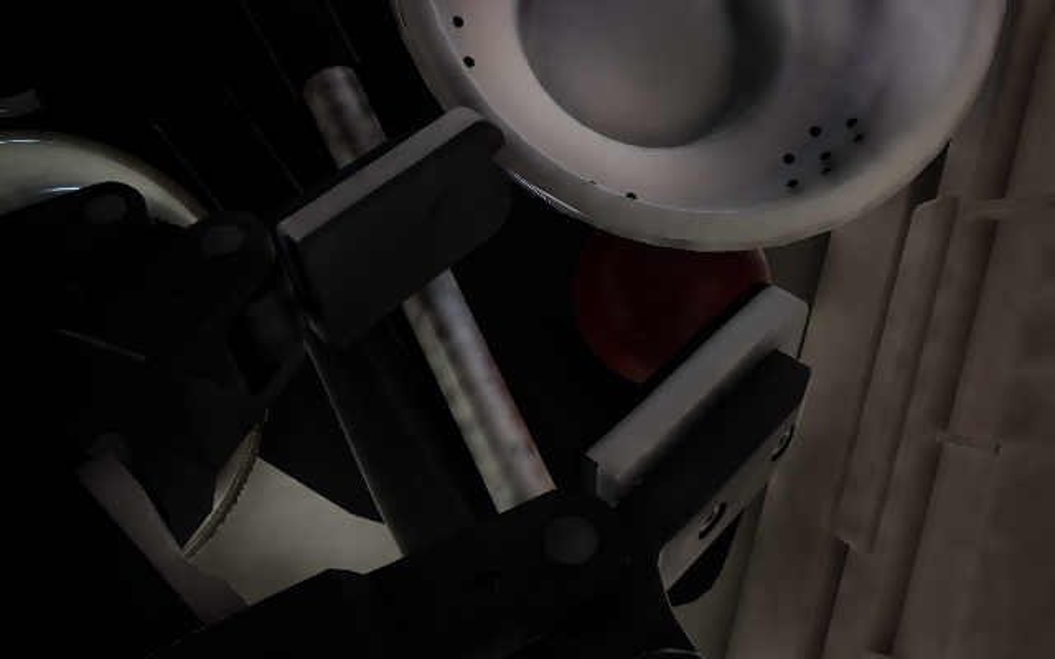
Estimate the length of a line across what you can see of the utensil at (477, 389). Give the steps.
True size ≈ 1.0 cm
Opposite edges: (448, 403), (502, 378)
Size in pixels = √((502 − 448)² + (403 − 378)²) = 60 px
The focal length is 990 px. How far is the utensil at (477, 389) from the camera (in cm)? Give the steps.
Distance from the camera = focal length × true size / size in pixels = 990 × 1.0 / 60 = 16.5 cm
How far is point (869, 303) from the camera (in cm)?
18.3
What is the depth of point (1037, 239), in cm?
14.5
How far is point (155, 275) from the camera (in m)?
0.122
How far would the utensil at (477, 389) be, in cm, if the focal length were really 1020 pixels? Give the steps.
Distance from the camera = focal length × true size / size in pixels = 1020 × 1.0 / 60 = 17.0 cm
